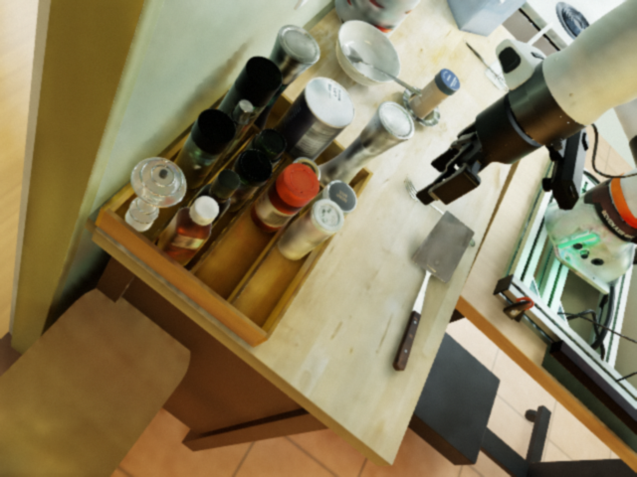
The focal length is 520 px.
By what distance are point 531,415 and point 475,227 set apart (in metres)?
1.429

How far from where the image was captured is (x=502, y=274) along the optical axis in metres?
1.025

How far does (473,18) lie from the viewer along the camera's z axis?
126.6cm

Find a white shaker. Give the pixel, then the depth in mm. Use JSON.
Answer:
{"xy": [309, 238], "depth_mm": 723}

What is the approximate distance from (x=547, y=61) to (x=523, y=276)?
54.8 cm

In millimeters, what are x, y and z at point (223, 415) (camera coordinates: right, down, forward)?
(-212, 396, 1162)

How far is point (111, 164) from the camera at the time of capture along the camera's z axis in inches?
22.80

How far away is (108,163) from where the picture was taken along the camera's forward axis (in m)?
0.566

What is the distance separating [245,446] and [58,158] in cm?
123.0

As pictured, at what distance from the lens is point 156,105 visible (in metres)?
0.557

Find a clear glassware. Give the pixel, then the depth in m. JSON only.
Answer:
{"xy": [166, 180], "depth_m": 0.590}

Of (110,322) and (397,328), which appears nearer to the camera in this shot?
(397,328)

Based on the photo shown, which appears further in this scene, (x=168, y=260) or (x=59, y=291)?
(x=59, y=291)

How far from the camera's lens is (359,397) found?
2.500 feet

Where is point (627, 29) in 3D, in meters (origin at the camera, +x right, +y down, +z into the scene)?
(0.282, -0.191, 0.475)

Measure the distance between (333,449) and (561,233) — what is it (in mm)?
1037

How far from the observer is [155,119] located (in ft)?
1.956

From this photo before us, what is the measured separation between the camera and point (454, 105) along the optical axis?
1.165m

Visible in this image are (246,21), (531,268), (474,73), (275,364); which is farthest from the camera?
(474,73)
